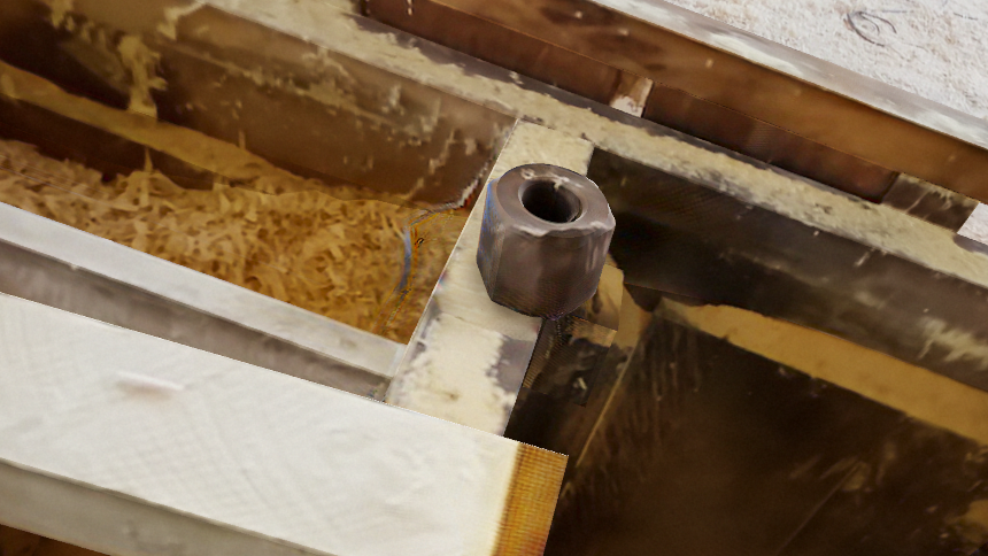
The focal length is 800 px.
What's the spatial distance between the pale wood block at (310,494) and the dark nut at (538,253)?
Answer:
12.0 cm
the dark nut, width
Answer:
4.6 cm
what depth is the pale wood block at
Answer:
18.4 cm
